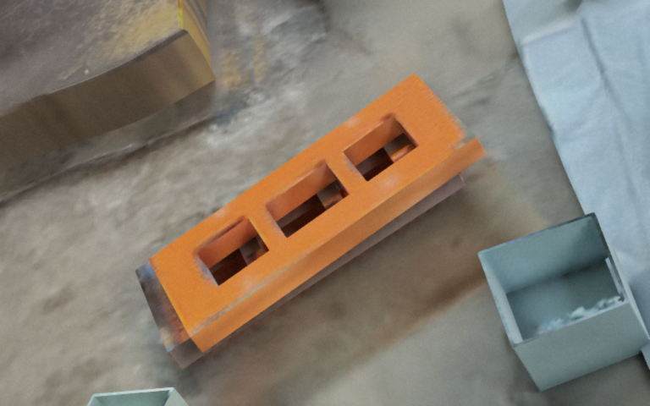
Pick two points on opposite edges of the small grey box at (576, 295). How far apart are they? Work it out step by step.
True size ≈ 6.0 cm
Edges: (503, 324), (625, 277)
Size in the image = √((625 - 503)² + (324 - 277)²) = 131 px
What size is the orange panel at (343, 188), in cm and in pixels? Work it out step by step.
True size ≈ 18.1 cm
Edges: (173, 307), (452, 112)
Size in the image = √((452 - 173)² + (307 - 112)²) = 340 px
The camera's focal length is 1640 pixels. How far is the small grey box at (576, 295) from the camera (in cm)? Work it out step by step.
Depth = focal length × true size / size in the image = 1640 × 6.0 / 131 = 75.1 cm
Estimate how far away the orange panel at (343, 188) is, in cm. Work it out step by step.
Depth = focal length × true size / size in the image = 1640 × 18.1 / 340 = 87.3 cm
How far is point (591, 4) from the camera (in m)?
0.936
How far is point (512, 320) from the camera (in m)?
0.787
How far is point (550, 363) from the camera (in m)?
0.753
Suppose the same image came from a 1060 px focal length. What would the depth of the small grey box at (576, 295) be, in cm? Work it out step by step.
Depth = focal length × true size / size in the image = 1060 × 6.0 / 131 = 48.5 cm
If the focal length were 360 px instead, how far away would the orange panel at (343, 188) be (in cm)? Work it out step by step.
Depth = focal length × true size / size in the image = 360 × 18.1 / 340 = 19.2 cm
